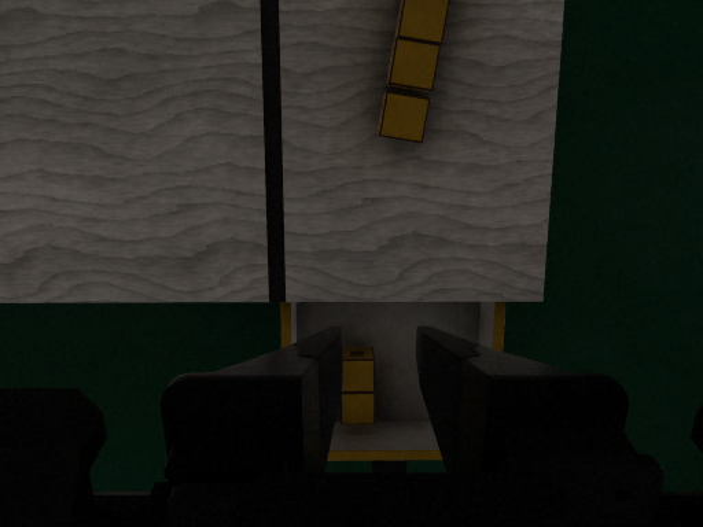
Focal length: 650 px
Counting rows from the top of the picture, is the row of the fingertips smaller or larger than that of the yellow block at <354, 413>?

Smaller.

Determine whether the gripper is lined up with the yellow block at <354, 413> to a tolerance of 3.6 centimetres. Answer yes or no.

No.

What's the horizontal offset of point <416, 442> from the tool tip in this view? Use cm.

Right: 1.7 centimetres.

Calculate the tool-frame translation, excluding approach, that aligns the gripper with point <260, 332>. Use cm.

Left: 5.5 centimetres / down: 6.0 centimetres.

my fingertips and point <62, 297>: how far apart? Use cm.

Approx. 11.5 centimetres.

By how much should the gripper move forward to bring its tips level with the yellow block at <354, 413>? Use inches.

Approx. 1.6 inches.

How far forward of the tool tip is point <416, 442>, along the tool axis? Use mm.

Approx. 34 millimetres.

